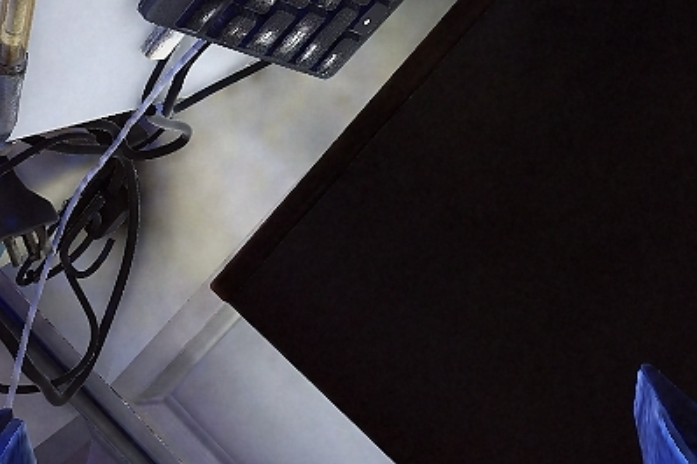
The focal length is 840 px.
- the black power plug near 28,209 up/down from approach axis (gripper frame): 6in down.
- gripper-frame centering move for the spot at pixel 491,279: 2in right, 7in down.
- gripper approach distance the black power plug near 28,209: 12in.
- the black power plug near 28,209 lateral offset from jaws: 7in left.
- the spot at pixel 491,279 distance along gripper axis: 10in.
